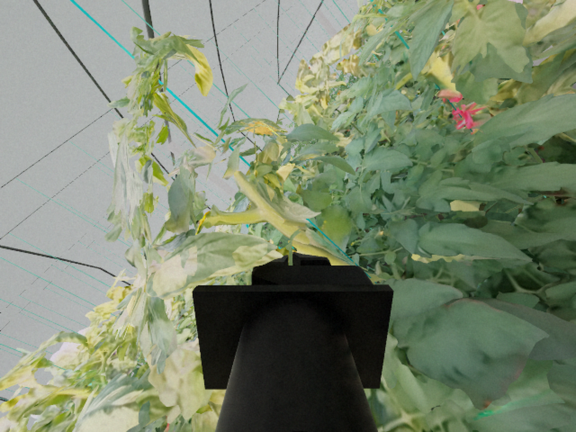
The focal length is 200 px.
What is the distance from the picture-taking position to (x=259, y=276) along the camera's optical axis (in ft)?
0.396

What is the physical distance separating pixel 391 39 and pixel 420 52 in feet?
0.866

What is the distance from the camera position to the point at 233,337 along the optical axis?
110 millimetres

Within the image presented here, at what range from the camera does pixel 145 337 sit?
15.7 cm

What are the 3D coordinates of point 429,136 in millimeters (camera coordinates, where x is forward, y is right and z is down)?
(406, 282, -159)

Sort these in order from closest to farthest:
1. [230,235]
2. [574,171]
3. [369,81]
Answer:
[230,235], [574,171], [369,81]

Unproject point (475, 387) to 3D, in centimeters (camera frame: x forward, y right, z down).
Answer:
(15.3, 14.1, 12.9)

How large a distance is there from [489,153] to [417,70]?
16.0cm

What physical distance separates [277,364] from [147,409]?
168 mm

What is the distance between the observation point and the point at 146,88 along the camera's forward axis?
0.496 ft

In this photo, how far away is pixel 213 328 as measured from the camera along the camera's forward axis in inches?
4.26

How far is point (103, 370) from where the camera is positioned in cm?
56.9

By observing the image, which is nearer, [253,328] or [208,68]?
[253,328]

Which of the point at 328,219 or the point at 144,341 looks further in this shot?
the point at 328,219

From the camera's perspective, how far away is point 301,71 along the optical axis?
81.6 cm

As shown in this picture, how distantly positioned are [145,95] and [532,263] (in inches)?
23.29

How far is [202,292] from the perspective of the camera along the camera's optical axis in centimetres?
10.3
